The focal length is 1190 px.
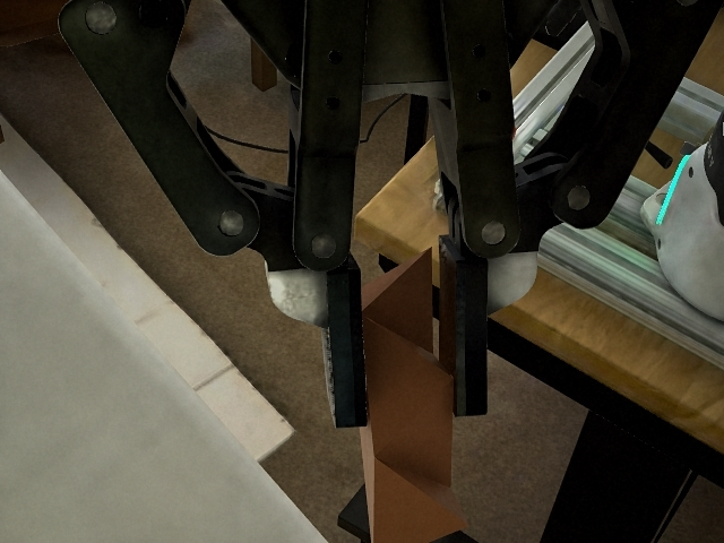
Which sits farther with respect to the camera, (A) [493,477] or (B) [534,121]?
(A) [493,477]

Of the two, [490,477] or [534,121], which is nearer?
[534,121]

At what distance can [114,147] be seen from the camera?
2075mm

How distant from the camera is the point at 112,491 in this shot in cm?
32.2

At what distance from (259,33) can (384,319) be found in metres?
0.08

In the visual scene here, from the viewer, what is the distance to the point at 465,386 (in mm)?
263

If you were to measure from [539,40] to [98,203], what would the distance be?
3.317ft

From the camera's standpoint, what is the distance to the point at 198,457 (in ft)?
1.08

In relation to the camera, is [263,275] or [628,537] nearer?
[628,537]

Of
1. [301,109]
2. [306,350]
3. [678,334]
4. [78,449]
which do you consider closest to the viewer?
[301,109]

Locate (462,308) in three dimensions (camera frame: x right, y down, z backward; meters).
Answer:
(0.022, 0.008, -0.257)

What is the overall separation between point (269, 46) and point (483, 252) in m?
0.06

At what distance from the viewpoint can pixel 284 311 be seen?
0.834 feet

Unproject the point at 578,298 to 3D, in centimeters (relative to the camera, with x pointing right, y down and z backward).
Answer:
(18.3, 2.2, -100.6)

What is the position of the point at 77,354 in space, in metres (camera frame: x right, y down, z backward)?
(-0.084, 0.024, -0.350)

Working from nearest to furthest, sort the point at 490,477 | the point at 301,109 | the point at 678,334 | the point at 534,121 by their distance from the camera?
the point at 301,109
the point at 678,334
the point at 534,121
the point at 490,477

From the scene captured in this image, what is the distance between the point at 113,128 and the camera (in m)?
2.10

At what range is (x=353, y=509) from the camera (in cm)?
152.2

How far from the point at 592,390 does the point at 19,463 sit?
2.438 feet

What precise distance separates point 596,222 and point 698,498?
1541 mm

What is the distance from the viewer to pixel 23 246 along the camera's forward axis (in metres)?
0.37

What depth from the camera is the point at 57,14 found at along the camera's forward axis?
1831mm

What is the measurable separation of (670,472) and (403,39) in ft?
2.88
